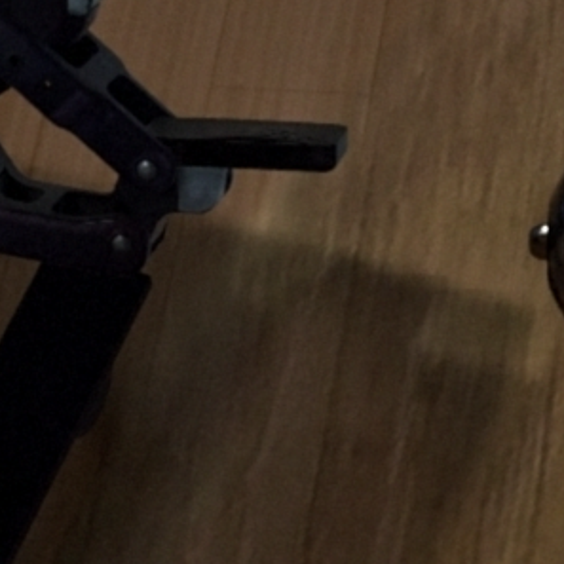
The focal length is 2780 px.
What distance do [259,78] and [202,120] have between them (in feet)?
4.123

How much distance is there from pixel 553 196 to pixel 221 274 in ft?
3.681

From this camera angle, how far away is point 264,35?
1.932 m

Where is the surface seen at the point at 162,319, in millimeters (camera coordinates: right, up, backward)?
(-78, -25, -1810)

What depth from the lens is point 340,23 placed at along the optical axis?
75.98 inches

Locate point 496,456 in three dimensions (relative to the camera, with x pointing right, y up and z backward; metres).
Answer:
(0.133, -0.108, -1.725)

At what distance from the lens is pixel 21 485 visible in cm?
163.5

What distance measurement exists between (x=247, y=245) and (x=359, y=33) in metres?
0.189

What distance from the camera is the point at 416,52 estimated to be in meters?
1.908

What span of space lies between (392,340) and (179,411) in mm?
143

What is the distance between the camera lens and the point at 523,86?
1881mm

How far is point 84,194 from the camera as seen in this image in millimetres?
672

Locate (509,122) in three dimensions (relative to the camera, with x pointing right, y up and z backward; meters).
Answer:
(0.153, 0.107, -1.866)

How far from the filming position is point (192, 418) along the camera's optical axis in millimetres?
1765

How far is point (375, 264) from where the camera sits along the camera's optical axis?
1.815 metres

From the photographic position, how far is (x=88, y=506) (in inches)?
68.46
